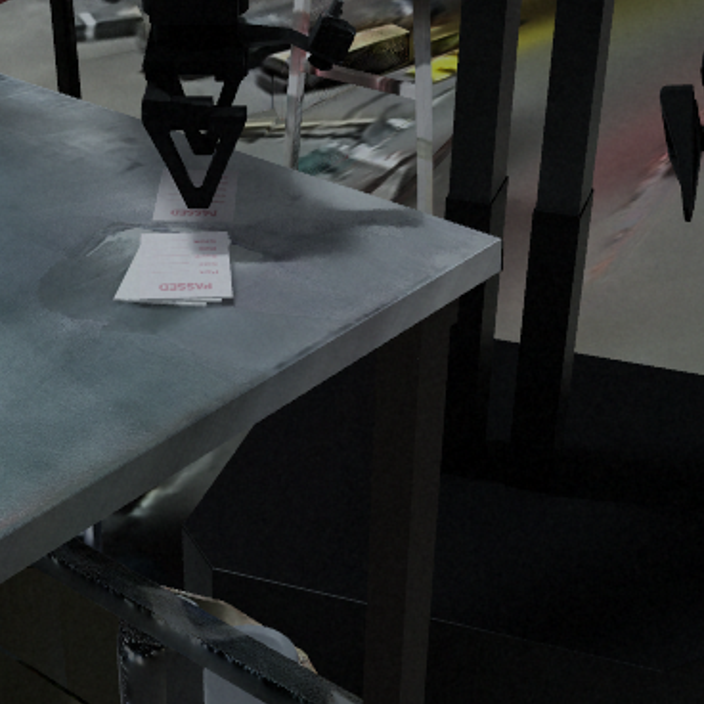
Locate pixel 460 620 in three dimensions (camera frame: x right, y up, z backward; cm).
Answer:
(11.2, -27.8, -154.3)

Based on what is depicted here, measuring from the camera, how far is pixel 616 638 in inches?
60.14

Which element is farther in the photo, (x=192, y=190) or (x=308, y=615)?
(x=308, y=615)

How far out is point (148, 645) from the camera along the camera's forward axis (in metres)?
1.483

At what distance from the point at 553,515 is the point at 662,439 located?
8.86 inches

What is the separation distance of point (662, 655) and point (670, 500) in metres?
0.276

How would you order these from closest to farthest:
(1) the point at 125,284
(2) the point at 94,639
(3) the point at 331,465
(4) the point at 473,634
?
1. (1) the point at 125,284
2. (4) the point at 473,634
3. (2) the point at 94,639
4. (3) the point at 331,465

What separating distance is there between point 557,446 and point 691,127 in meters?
0.871

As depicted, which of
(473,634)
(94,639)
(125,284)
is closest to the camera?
(125,284)

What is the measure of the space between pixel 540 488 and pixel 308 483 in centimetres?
26.9

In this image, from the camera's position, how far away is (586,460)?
71.27 inches

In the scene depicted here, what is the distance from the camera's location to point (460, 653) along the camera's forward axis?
155.4cm

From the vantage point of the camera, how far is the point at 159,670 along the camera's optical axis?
4.892 ft

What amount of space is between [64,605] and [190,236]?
745mm

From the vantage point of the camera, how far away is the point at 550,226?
1.587 m

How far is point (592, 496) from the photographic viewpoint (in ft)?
5.723

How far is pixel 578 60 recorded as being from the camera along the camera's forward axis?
1497 millimetres

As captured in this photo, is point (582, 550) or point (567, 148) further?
point (582, 550)

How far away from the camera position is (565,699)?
1.539 metres

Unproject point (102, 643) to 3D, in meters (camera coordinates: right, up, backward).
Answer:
(-0.276, -0.323, -1.639)

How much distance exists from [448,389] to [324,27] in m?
0.772

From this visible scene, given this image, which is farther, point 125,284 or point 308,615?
point 308,615

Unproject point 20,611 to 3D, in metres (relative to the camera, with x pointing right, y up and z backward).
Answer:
(-0.363, -0.284, -1.620)
